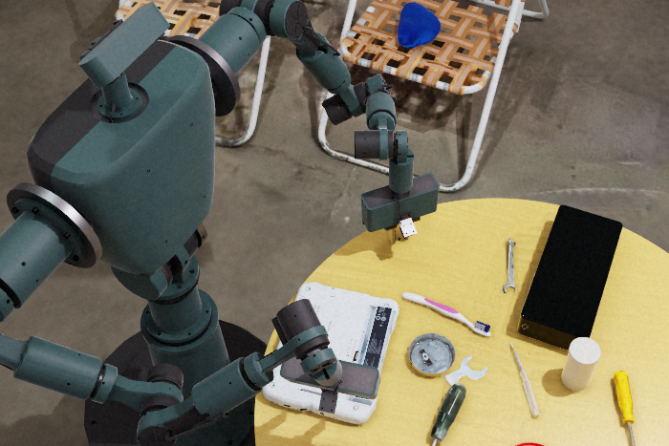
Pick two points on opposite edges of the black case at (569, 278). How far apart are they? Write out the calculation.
Physical span ≈ 13.2 cm
Endpoints: (537, 268), (603, 289)
Span in pixels = sqrt((603 - 537)^2 + (289 - 268)^2) = 69 px
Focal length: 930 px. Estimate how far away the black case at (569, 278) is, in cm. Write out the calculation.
Distance from the camera = focal length * physical span / span in pixels = 930 * 13.2 / 69 = 177.9 cm
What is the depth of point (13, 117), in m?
3.25
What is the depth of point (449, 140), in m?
3.18
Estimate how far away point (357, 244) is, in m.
1.95
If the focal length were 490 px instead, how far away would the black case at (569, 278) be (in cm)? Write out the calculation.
Distance from the camera = focal length * physical span / span in pixels = 490 * 13.2 / 69 = 93.7 cm
